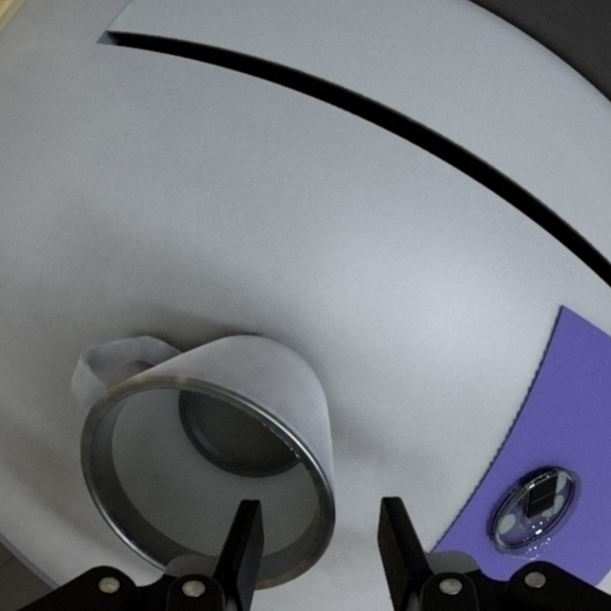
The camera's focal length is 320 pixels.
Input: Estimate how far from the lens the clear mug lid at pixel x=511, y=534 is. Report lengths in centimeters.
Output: Approx. 16.8 cm.
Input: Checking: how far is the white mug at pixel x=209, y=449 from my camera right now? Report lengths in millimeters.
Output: Approx. 170 mm.
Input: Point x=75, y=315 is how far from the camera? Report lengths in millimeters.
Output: Approx. 181 mm.
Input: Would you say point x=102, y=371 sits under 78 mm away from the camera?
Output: No.
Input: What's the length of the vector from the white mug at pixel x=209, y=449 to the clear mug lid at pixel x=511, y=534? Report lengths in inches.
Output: Approx. 9.1 in.
